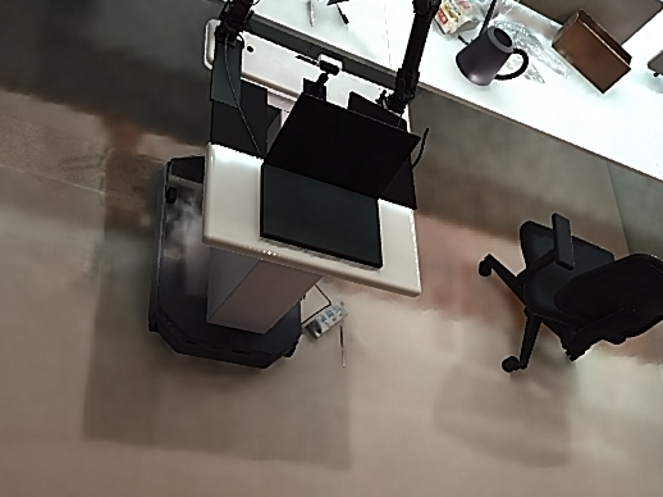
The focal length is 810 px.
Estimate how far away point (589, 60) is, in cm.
349.7
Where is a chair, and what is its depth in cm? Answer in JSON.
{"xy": [621, 306], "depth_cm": 317.8}
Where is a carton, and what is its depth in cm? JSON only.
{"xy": [609, 58], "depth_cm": 345.9}
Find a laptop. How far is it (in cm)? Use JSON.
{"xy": [324, 156], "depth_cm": 228.4}
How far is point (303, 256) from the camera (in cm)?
221.5
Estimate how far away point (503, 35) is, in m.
3.024
